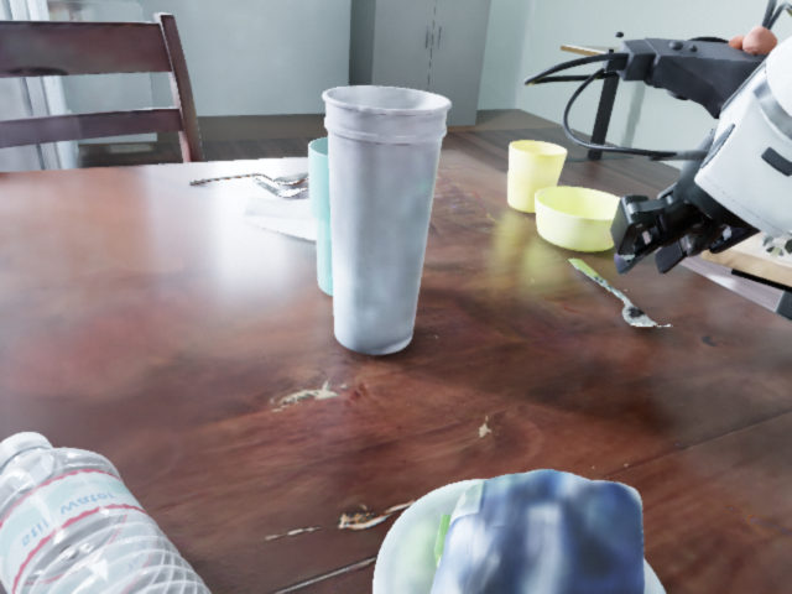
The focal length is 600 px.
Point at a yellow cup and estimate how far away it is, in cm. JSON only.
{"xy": [529, 177], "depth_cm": 79.9}
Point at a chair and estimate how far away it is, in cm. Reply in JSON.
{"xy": [53, 52], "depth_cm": 90.8}
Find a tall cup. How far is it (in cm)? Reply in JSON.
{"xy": [383, 274], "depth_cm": 45.5}
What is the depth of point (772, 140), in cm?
37.0
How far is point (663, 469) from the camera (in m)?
0.400
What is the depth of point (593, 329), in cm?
55.9
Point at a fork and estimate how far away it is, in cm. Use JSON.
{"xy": [630, 316], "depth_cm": 58.0}
